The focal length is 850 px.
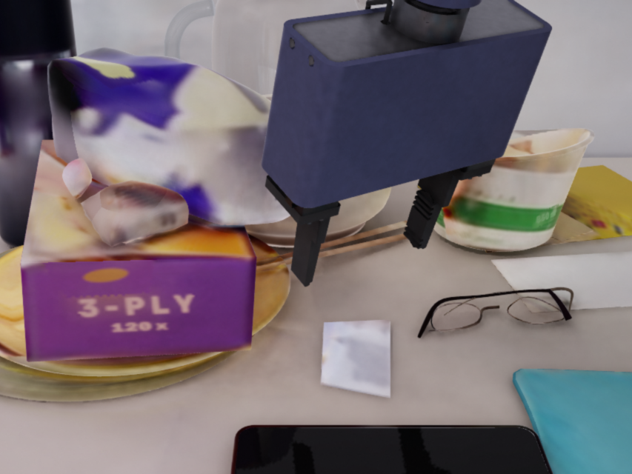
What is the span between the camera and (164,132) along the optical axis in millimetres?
549

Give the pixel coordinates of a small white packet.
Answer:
(355,353)

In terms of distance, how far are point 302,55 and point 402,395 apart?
236mm

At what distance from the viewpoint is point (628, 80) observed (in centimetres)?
91.5

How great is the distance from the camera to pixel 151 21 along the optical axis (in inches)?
34.43

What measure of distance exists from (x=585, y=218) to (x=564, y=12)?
24.3 centimetres

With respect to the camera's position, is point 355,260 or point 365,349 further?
point 355,260

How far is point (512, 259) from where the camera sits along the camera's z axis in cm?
69.7

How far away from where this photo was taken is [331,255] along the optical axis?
68.4 centimetres

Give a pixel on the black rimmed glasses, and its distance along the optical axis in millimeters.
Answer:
[441,315], 605 millimeters

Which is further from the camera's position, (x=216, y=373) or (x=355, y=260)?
(x=355, y=260)

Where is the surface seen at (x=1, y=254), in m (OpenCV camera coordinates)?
(-0.255, 0.014, 0.683)

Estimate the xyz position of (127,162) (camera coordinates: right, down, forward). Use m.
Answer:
(-0.126, -0.050, 0.562)

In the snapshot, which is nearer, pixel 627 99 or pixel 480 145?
pixel 480 145

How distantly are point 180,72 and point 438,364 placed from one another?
0.258 metres

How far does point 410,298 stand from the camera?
2.101 feet

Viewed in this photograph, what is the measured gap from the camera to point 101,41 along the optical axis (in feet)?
2.892

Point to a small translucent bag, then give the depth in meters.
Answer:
(109, 215), 0.505 meters

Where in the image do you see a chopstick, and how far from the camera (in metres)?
(372, 243), 0.708 metres

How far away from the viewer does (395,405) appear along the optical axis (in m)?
0.520

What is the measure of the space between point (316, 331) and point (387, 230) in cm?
17.2
